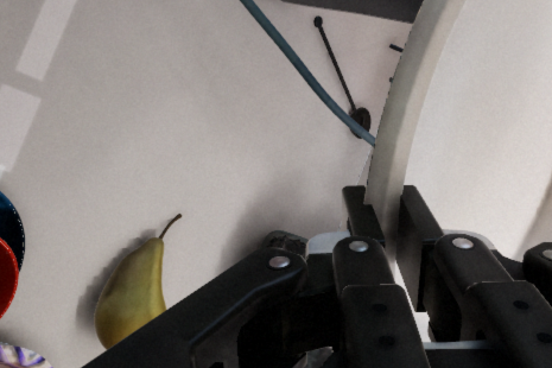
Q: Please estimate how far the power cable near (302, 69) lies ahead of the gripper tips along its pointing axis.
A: About 0.345m
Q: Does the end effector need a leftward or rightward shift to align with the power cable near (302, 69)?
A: Left
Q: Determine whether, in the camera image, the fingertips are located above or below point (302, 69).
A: Below
